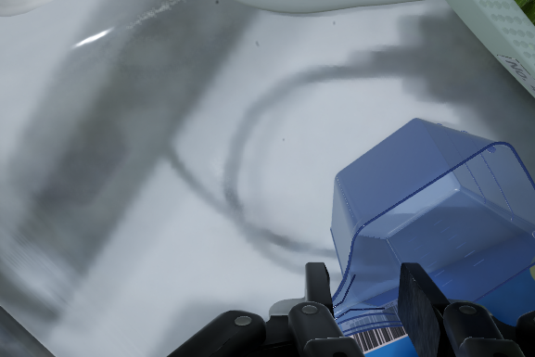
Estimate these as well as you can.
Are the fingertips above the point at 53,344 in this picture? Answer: Yes.
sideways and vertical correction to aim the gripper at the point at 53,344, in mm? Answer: Slide 164 millimetres to the left and 71 millimetres down.
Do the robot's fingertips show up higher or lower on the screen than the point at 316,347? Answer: In the image, the robot's fingertips appear higher than the point at 316,347.
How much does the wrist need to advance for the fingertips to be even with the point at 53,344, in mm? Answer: About 77 millimetres along the axis.
